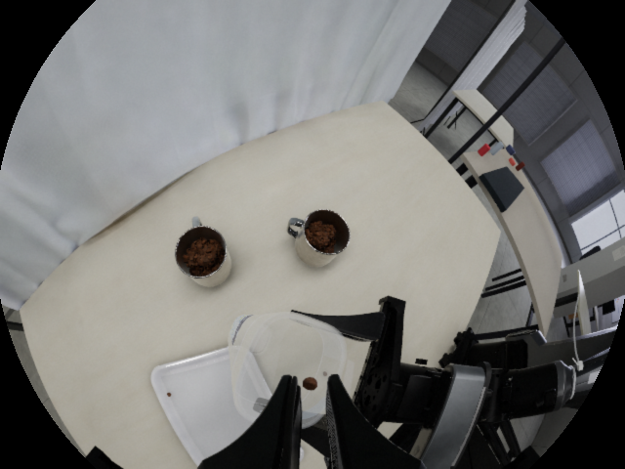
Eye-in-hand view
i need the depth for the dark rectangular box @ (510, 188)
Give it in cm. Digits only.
78.6
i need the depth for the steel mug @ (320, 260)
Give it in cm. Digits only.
36.8
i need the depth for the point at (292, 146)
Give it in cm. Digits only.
51.6
